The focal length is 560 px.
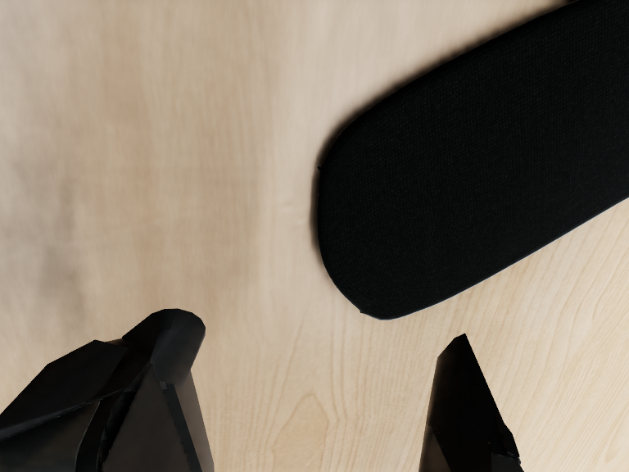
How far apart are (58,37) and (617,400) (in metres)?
0.316

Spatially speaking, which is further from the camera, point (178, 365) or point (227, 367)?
point (227, 367)

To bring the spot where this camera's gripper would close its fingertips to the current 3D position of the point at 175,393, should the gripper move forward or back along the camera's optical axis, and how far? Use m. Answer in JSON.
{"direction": "back", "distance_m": 0.026}

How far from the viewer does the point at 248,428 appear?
206mm

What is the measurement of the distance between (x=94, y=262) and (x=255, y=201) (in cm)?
4.2

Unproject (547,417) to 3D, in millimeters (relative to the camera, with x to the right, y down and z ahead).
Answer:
(122, 95, 284)

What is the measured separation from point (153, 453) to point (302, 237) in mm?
81

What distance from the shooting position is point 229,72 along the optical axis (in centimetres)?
12.2

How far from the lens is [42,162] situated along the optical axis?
0.122 meters

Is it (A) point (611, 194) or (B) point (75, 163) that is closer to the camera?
(B) point (75, 163)

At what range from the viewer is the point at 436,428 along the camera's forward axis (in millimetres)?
94

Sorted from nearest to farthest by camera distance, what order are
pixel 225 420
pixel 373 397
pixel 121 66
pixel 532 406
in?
pixel 121 66, pixel 225 420, pixel 373 397, pixel 532 406

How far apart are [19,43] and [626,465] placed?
1.411 feet

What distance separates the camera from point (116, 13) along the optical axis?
108 millimetres

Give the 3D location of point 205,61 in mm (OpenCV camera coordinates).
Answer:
(-23, -37, 119)

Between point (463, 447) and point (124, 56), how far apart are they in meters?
0.097

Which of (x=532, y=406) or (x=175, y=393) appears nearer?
(x=175, y=393)

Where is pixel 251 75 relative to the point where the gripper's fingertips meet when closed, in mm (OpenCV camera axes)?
(-16, -61, 6)

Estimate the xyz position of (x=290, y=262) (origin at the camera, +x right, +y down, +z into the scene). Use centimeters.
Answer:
(-0.7, 0.8, 16.1)

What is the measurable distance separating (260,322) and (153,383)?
0.090 m

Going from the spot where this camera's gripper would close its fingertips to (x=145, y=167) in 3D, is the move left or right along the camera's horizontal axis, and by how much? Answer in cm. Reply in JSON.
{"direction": "left", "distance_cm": 4.1}

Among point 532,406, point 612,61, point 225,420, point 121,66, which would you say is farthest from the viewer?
point 532,406

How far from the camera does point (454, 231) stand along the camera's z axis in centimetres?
16.6

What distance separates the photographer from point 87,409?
76mm

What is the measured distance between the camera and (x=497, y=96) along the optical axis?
14.0 centimetres

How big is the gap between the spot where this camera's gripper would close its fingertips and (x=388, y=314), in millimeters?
68

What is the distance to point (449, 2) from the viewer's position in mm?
126
